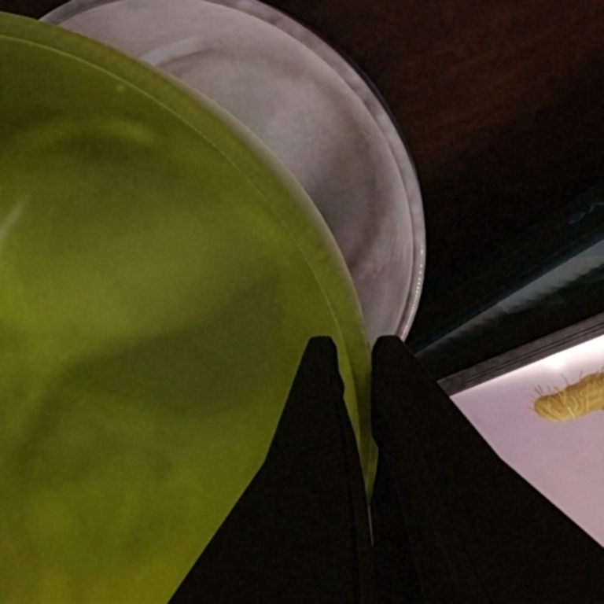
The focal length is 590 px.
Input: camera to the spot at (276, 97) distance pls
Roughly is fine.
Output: 0.17 metres.
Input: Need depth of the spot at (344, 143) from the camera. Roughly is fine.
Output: 0.17 metres.
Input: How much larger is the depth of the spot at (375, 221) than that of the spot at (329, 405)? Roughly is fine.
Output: 0.11 metres.
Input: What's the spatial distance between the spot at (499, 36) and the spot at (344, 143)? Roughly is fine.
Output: 0.05 metres.
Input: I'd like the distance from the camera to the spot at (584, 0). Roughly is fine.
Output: 0.16 metres.
